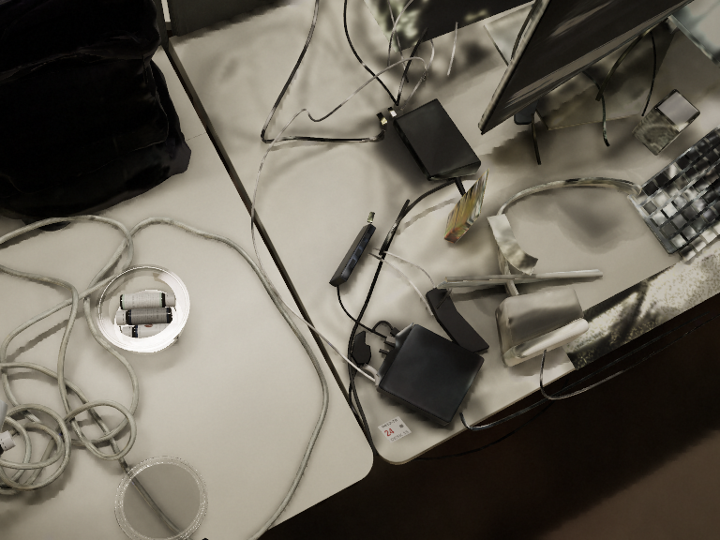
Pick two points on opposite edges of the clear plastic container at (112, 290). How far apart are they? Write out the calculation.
Physical span ≈ 12.6 cm
Opposite edges: (99, 293), (185, 322)
Span in pixels = √((185 - 99)² + (322 - 293)²) = 91 px
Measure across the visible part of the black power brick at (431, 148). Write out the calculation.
Physical span ≈ 8.6 cm
Opposite edges: (414, 160), (459, 130)
Span in pixels = √((459 - 414)² + (160 - 130)²) = 54 px
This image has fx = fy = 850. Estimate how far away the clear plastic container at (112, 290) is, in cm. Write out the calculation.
Distance from the camera = focal length · physical span / span in pixels = 850 · 12.6 / 91 = 117.7 cm
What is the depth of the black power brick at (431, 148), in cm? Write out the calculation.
Distance from the camera = focal length · physical span / span in pixels = 850 · 8.6 / 54 = 135.4 cm
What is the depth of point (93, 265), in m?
1.281
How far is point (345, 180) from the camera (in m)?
1.374
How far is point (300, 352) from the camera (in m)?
1.276
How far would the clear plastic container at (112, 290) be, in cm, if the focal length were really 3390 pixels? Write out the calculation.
Distance from the camera = focal length · physical span / span in pixels = 3390 · 12.6 / 91 = 469.4 cm
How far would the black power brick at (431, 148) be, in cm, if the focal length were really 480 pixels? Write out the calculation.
Distance from the camera = focal length · physical span / span in pixels = 480 · 8.6 / 54 = 76.4 cm
